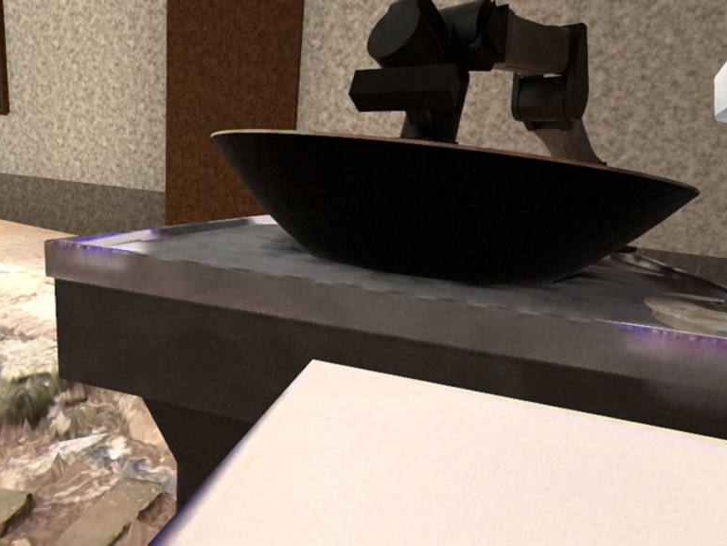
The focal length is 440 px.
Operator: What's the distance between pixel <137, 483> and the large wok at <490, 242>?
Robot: 46.1 inches
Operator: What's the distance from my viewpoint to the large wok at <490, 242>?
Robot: 13.7 inches
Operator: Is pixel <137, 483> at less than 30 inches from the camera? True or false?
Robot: false
